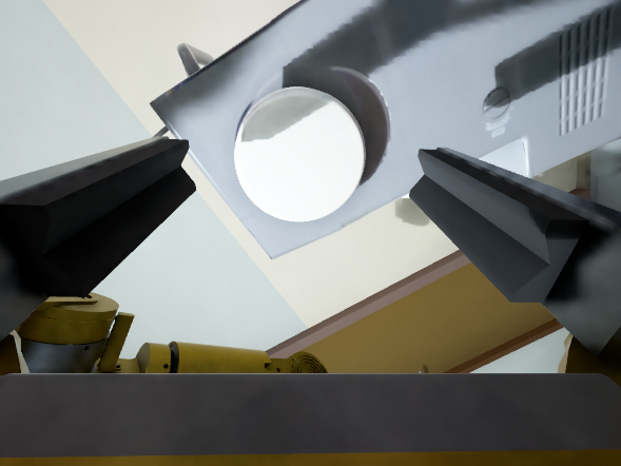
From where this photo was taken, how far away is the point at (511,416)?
1.8 cm.
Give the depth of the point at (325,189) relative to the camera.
15.5 cm.
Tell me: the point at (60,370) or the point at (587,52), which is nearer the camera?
The point at (587,52).
